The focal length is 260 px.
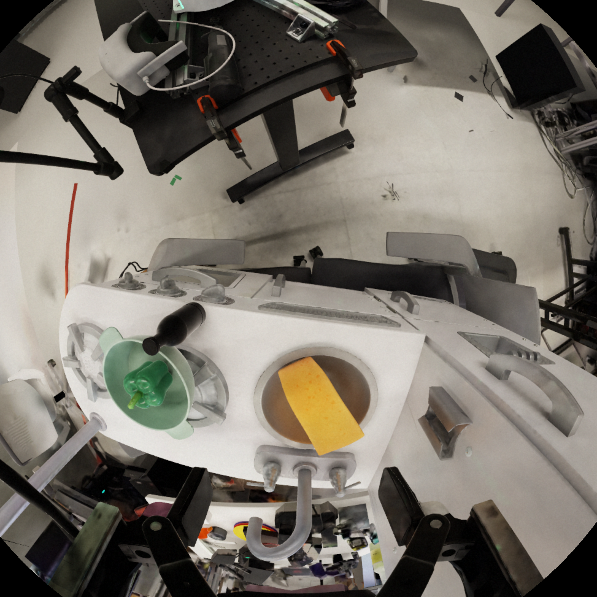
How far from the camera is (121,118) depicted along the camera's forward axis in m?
0.355

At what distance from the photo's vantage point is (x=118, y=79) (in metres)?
0.244

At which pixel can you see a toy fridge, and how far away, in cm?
[548, 400], 14.4 cm

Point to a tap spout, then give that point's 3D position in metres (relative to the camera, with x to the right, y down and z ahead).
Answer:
[303,494], at (0.008, 0.260, 0.280)

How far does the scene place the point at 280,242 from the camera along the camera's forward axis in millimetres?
1153

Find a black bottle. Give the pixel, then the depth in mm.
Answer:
[170,334], 227 mm

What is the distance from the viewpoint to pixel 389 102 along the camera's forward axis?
98.1cm

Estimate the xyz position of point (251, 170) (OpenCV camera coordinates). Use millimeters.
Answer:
(-212, -585, 1088)

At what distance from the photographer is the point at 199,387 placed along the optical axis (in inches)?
12.25

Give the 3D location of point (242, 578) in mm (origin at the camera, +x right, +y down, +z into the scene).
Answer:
(-237, 1236, 655)

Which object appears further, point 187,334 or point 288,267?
point 288,267

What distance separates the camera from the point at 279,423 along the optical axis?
34.9cm

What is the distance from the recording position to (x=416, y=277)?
0.724m

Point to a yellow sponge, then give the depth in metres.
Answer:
[331, 429], 0.265 metres

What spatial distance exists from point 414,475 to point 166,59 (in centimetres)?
70.5

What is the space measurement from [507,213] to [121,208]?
6.934 feet

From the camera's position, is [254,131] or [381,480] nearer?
[381,480]

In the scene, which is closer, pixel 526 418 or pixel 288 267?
pixel 526 418

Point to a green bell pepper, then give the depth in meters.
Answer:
[153,386], 0.235 meters

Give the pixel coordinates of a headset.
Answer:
(137, 48)

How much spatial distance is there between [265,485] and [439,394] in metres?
0.251

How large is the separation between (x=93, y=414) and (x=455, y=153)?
165.4 cm

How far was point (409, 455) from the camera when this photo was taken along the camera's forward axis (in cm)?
27.3
